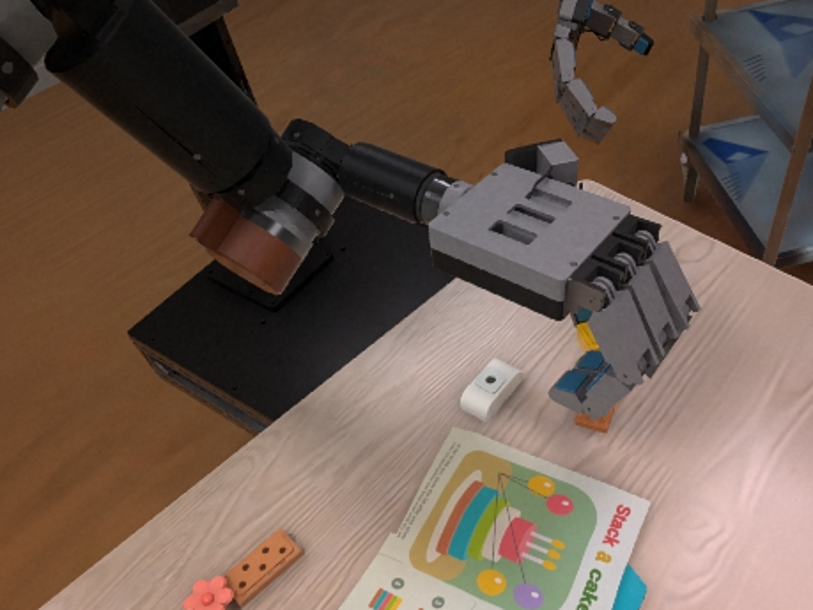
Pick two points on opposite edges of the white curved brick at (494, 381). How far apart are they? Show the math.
Actual size ≈ 6.2 cm
Endpoints: (469, 412), (509, 365)
Size in the image = √((509 - 469)² + (412 - 365)²) = 62 px
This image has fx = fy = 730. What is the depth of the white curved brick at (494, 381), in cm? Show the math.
Distance = focal length × actual size / size in the image = 730 × 6.2 / 62 = 73.0 cm
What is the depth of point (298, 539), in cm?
64.3
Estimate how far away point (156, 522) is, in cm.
66.8
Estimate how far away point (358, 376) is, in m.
0.76
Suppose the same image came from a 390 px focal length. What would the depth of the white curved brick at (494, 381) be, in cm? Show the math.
Distance = focal length × actual size / size in the image = 390 × 6.2 / 62 = 39.0 cm
